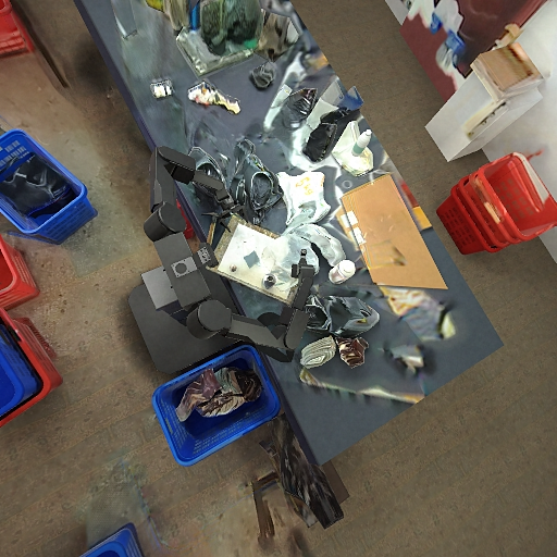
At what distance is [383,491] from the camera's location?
2220 millimetres

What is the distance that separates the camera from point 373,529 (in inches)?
84.78

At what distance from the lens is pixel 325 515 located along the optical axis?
181.1 cm

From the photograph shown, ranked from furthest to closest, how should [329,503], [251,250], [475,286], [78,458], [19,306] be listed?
[475,286] → [19,306] → [78,458] → [329,503] → [251,250]

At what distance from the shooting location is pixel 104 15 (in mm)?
1897

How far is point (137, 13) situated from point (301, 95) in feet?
3.775

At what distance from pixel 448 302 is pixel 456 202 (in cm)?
110.3

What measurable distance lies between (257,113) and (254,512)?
100.38 inches

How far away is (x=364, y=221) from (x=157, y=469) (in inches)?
80.59

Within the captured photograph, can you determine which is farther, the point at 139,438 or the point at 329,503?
the point at 139,438

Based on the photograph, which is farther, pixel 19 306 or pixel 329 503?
pixel 19 306

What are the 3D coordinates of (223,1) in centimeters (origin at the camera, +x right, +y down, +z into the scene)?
(-35.3, -177.7, 201.3)

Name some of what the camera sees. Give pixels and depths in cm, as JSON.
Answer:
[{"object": "white plastic bag", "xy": [299, 188], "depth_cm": 174.4}, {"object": "granite stone slab", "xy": [224, 240], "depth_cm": 167.0}, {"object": "white board", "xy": [252, 237], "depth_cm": 169.7}]

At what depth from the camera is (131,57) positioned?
73.22 inches

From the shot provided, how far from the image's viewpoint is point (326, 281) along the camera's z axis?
1731 mm

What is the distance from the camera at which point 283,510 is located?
2092mm

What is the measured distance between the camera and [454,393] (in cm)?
246.9

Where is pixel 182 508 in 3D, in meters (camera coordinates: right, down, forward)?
(-0.615, 1.471, 2.004)
